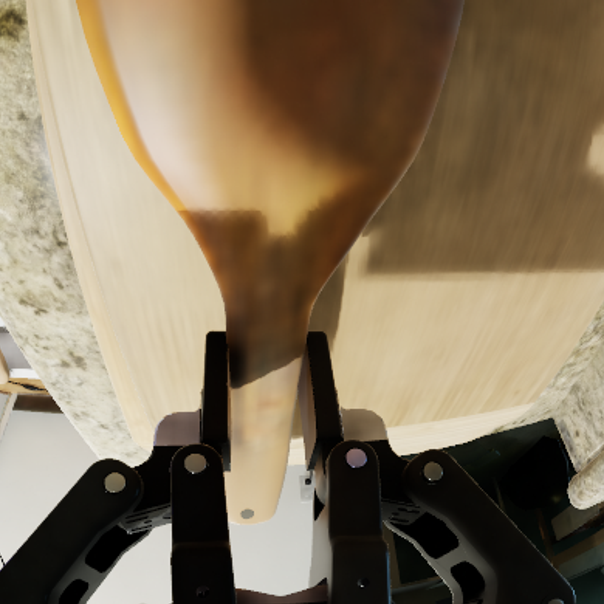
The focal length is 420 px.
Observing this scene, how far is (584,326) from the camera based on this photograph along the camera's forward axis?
0.776 feet

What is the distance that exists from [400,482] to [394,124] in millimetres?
81

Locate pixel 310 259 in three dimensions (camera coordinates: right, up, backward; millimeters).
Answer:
(2, 10, -99)

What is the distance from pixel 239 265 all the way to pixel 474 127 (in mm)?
104

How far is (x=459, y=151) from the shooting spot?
0.14 meters

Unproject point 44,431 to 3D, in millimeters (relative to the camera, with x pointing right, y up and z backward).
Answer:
(-1125, -621, -1582)

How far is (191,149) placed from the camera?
0.252 ft

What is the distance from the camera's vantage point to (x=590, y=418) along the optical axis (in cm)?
33.7

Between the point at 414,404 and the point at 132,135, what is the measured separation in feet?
0.79

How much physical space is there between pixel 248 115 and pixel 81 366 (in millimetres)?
243

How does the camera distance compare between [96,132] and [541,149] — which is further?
[541,149]

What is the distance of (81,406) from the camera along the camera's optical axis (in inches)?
11.48

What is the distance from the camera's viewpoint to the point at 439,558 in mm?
93

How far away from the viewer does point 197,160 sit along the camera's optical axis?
3.10 inches

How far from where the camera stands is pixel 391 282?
185mm

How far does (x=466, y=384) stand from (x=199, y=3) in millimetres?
257

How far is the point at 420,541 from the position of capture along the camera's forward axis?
9.9 centimetres

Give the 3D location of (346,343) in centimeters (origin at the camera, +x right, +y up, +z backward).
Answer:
(2.2, -2.1, -21.0)

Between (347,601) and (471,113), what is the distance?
5.85 inches

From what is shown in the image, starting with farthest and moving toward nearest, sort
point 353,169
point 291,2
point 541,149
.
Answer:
1. point 541,149
2. point 353,169
3. point 291,2

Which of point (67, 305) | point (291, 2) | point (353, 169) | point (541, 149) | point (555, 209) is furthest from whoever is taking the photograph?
point (67, 305)

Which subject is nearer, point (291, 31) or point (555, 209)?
point (291, 31)

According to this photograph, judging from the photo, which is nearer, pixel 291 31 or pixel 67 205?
pixel 291 31
